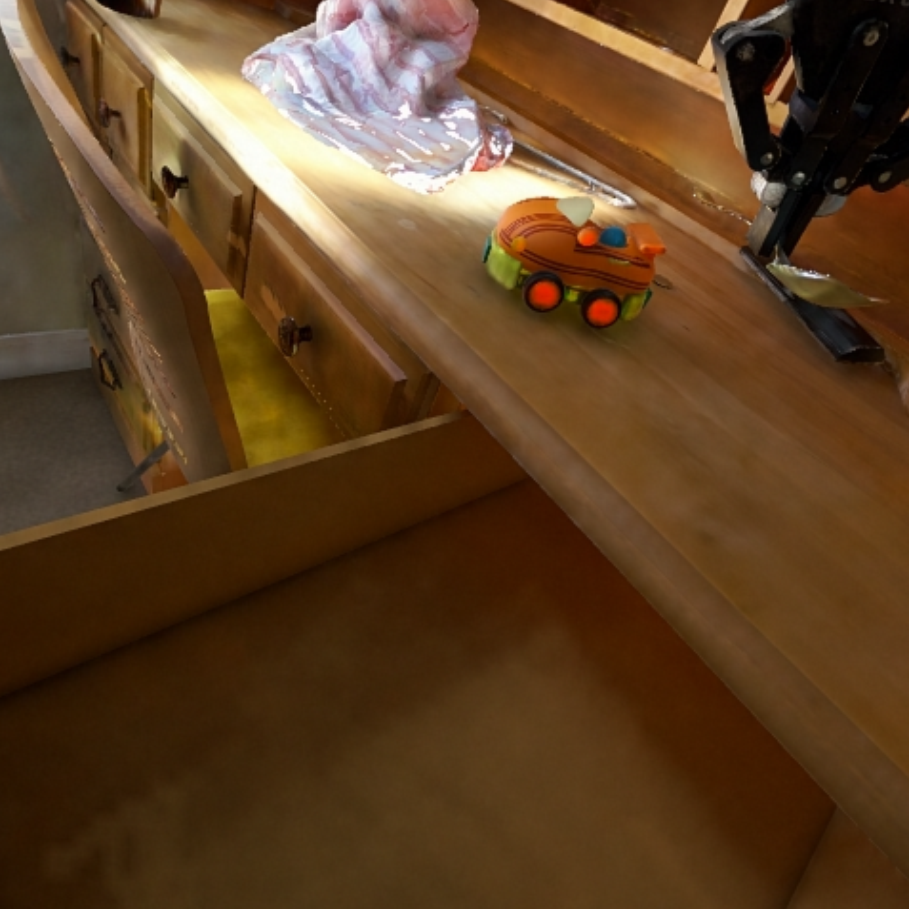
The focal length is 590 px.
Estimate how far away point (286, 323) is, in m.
0.439
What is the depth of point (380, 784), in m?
0.299
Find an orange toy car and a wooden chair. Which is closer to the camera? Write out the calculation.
Orange toy car: pixel (570, 269), depth ≈ 39.2 cm
Wooden chair: pixel (109, 212), depth ≈ 29.8 cm
Compare the depths: 29.8 < 39.2
Answer: wooden chair
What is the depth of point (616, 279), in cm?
40.3
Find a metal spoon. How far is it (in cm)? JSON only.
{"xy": [797, 282], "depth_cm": 25.2}
